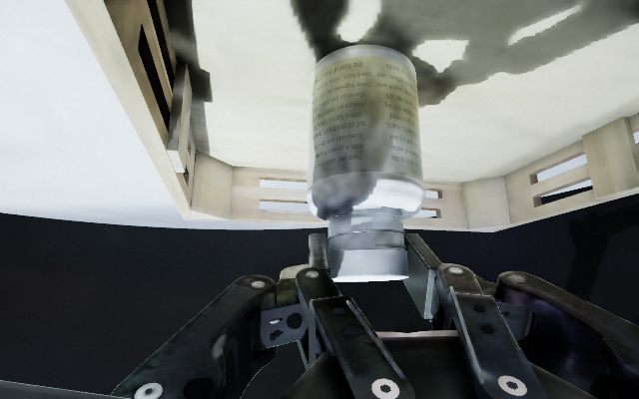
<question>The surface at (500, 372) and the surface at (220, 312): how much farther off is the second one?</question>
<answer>roughly 2.6cm</answer>
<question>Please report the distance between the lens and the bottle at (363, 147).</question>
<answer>roughly 15.3cm</answer>
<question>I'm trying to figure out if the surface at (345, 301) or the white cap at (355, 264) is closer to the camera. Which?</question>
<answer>the surface at (345, 301)</answer>
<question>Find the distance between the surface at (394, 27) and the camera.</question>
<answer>roughly 16.0cm</answer>
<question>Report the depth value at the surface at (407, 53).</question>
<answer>roughly 17.7cm</answer>
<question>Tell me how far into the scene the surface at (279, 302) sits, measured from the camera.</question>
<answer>roughly 11.8cm</answer>
